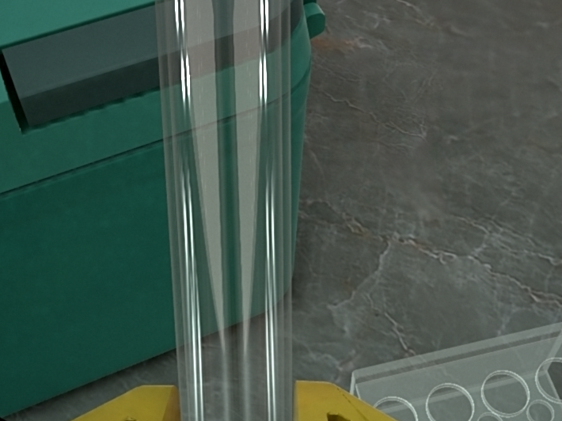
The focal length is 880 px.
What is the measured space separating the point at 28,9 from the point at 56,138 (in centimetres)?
3.3

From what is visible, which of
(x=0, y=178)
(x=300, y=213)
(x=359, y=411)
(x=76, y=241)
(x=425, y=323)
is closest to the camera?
(x=359, y=411)

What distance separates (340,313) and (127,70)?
161 millimetres

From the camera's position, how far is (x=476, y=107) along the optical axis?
396 millimetres

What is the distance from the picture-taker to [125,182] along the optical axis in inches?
9.12

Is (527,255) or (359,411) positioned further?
(527,255)

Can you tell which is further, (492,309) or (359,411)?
(492,309)

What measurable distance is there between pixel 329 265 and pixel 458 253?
5.2cm

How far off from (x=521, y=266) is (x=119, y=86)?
0.201 metres

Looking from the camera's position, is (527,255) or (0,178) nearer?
(0,178)

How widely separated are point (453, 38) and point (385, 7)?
0.039 m

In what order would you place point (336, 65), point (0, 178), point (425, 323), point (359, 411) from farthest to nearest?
point (336, 65) → point (425, 323) → point (0, 178) → point (359, 411)

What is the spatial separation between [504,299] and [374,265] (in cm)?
5.2

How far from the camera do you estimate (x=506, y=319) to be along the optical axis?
1.097ft

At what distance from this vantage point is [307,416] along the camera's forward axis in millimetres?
108

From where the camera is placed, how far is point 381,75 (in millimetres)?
408

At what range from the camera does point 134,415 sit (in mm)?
110

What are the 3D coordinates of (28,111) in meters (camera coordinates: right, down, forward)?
(-0.058, -0.023, 0.202)

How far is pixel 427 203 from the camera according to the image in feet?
1.199

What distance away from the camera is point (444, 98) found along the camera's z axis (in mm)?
399

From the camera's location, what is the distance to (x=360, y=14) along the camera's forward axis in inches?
17.00

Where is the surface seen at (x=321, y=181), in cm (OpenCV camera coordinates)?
(1.7, -1.2, 37.3)

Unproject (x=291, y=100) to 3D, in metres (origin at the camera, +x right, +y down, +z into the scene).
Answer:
(0.003, -0.030, 0.236)
